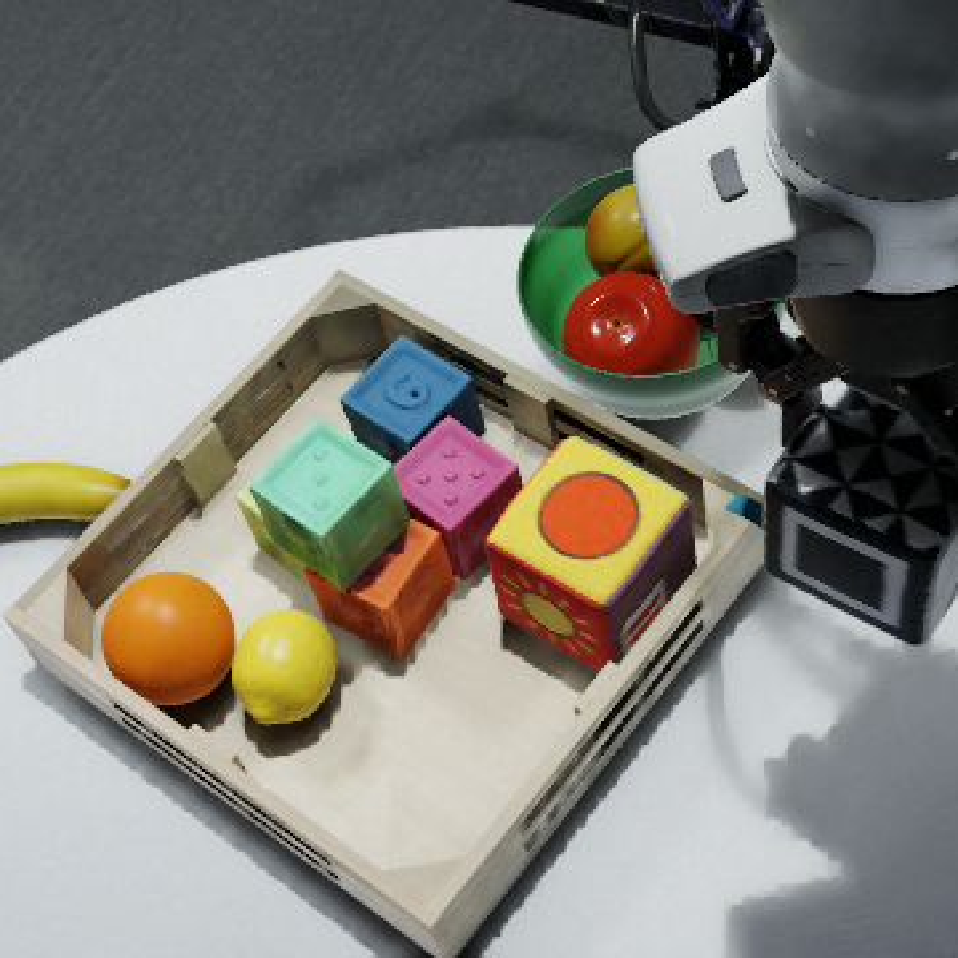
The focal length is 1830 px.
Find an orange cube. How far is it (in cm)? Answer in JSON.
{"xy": [387, 600], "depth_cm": 93.5}
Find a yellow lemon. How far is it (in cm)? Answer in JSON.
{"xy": [283, 645], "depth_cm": 93.1}
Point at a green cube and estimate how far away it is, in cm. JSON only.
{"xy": [310, 496], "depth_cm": 91.6}
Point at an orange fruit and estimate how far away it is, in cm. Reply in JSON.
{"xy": [153, 624], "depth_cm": 93.1}
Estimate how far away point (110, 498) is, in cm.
104.0
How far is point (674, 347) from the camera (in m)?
0.986
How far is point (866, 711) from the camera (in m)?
0.923
